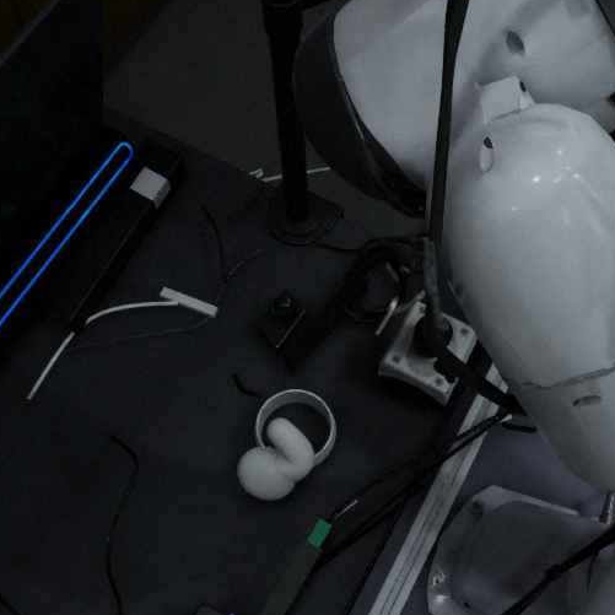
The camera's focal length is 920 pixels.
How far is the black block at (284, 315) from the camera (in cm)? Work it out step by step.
Actual size ~ 5.7 cm
Endpoints: (265, 342), (297, 299)
Apparent size = sqrt((297 - 265)**2 + (342 - 299)**2) = 54 px
Distance = focal length * actual size / apparent size = 920 * 5.7 / 54 = 97.1 cm
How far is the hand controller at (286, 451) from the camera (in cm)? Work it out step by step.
Actual size ~ 11.6 cm
Endpoints: (267, 500), (310, 393)
Apparent size = sqrt((310 - 267)**2 + (500 - 393)**2) = 115 px
Distance = focal length * actual size / apparent size = 920 * 11.6 / 115 = 92.8 cm
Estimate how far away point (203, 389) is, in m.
0.944
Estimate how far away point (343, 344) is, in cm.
97.1
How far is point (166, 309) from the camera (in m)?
0.978
